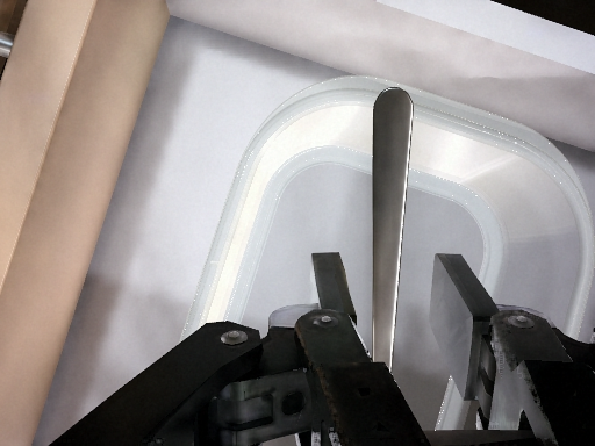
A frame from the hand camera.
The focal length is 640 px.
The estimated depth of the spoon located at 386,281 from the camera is 22.9 cm.
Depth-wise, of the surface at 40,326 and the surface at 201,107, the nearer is the surface at 40,326.
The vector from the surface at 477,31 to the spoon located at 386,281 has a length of 8.9 cm.
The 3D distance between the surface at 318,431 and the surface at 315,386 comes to 0.7 cm.
